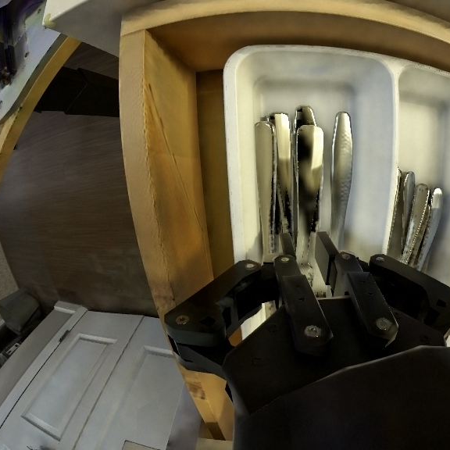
[request] How much reach is still needed along the approach axis to get level with pixel 400,157, in centimetres?
[reply] approx. 2.4 centimeters
[request] To get the tool pointing straight at the metal utensil at 406,219, which way do I go and by how much, in centimetres?
[reply] right by 9.5 centimeters and up by 1.5 centimeters
[request] Say whether pixel 444,96 is less than 20 centimeters from the pincer tips.
[reply] yes
